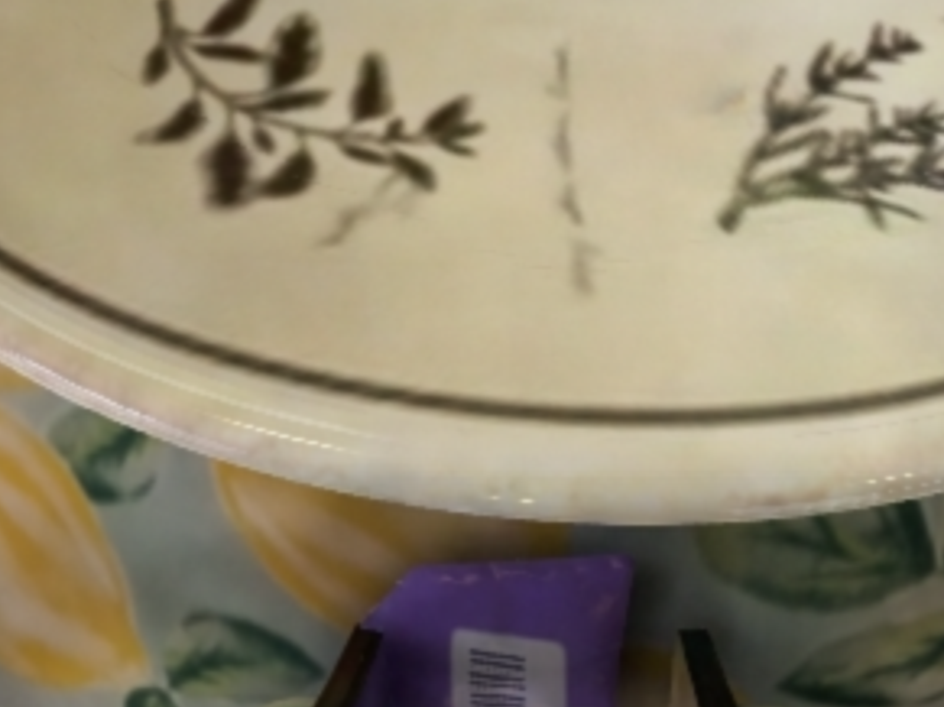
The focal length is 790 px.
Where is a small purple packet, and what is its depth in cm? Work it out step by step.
Position in the image: (517, 702)
Endpoints: (389, 673), (616, 688)
Apparent size = √((616 - 389)² + (688 - 673)²) = 227 px
True size ≈ 4.7 cm
Distance from the camera = focal length · true size / apparent size = 790 · 4.7 / 227 = 16.4 cm
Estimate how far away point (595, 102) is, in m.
0.114
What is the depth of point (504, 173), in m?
0.106
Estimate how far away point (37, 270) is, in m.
0.075
